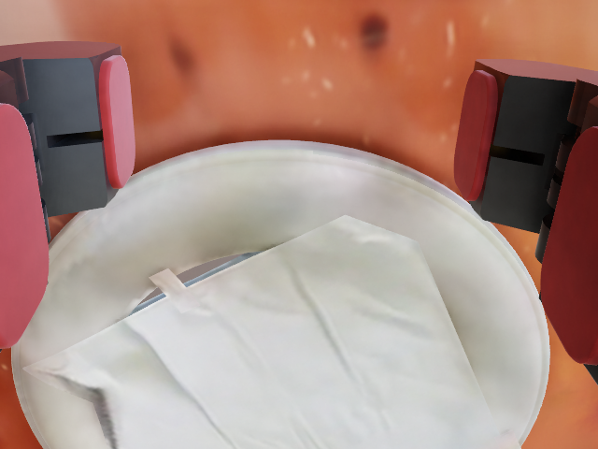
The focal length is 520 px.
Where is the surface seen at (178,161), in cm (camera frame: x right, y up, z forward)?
(-4.3, 2.3, 18.8)

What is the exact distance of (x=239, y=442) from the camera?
0.25 metres

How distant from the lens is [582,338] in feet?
0.26

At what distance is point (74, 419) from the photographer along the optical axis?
23.6 cm

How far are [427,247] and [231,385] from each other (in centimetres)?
10.6

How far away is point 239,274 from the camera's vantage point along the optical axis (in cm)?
20.4

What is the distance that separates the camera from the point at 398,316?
0.21 m

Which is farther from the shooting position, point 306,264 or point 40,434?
point 40,434

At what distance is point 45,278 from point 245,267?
0.368 feet

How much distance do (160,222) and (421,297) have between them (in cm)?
10.5

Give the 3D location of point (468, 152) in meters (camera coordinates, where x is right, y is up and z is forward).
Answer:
(0.048, 0.020, 0.148)

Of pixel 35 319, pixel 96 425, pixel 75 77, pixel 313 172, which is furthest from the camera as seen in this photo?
pixel 96 425

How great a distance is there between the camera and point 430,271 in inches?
7.89

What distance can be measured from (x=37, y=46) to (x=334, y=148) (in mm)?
98

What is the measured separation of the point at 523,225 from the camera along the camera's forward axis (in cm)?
13.5

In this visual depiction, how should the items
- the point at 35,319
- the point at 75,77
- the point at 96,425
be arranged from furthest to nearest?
the point at 96,425
the point at 35,319
the point at 75,77

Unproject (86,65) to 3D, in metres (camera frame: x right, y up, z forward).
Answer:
(-0.050, 0.038, 0.123)

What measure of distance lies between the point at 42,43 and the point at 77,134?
3.5 cm

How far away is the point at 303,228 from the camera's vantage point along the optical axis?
192 millimetres

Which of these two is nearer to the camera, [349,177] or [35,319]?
[349,177]

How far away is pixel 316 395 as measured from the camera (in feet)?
0.77

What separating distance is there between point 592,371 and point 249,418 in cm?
18.8

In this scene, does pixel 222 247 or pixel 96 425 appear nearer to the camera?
pixel 222 247
